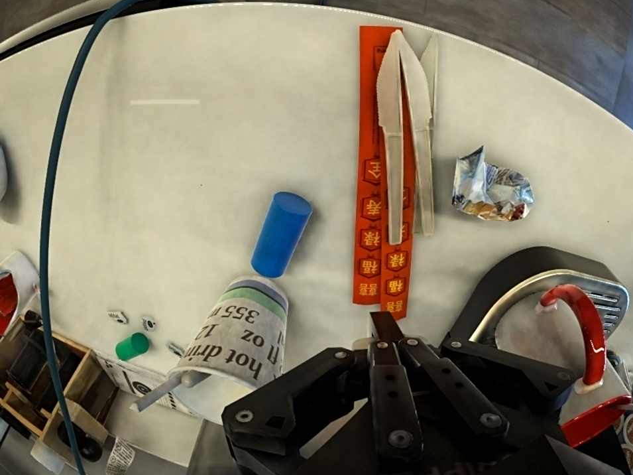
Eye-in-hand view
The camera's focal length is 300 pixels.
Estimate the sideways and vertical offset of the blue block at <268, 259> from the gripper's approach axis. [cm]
left by 7.0 centimeters, up by 2.8 centimeters

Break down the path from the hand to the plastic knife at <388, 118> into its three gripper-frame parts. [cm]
right by 1.2 centimeters, up by 12.4 centimeters, forward by 3.1 centimeters

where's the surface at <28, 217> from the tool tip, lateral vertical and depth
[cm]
left by 42.7 centimeters, up by 7.4 centimeters, forward by 11.6 centimeters

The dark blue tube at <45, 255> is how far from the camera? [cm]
15.8 centimeters

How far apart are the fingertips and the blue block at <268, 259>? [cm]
9.7 centimeters

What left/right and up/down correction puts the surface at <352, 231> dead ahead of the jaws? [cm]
left by 0.6 centimeters, up by 4.6 centimeters

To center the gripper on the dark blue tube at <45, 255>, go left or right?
left

